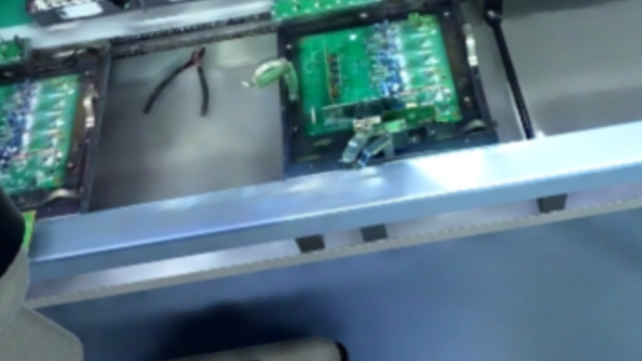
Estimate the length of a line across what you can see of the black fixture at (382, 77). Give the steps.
True span ≈ 27.0 cm
Opposite edges: (279, 95), (476, 61)
Span in pixels = √((476 - 279)² + (95 - 61)²) = 200 px
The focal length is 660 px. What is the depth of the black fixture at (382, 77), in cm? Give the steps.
Distance from the camera = focal length · true span / span in pixels = 660 · 27.0 / 200 = 89.1 cm
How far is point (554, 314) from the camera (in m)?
1.383
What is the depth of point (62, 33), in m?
0.994
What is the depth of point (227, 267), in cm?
88.0
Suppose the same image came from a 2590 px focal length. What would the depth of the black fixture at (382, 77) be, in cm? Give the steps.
Distance from the camera = focal length · true span / span in pixels = 2590 · 27.0 / 200 = 349.6 cm
